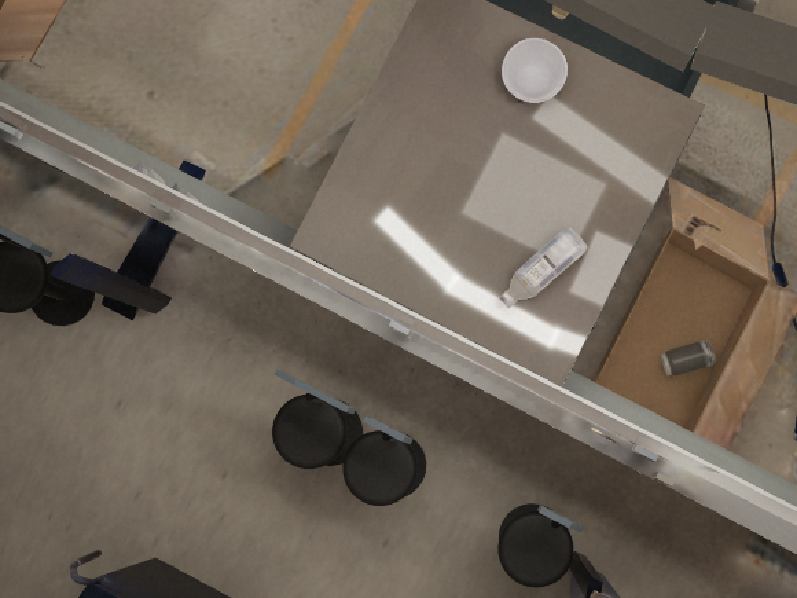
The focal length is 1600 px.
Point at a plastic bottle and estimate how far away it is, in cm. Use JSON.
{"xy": [525, 283], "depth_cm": 316.2}
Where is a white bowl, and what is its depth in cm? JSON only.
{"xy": [532, 69], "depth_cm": 326.2}
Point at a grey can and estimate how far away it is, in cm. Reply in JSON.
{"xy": [704, 349], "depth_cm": 386.6}
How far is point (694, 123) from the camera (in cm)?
324.4
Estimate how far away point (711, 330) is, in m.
3.935
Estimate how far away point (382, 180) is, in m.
3.257
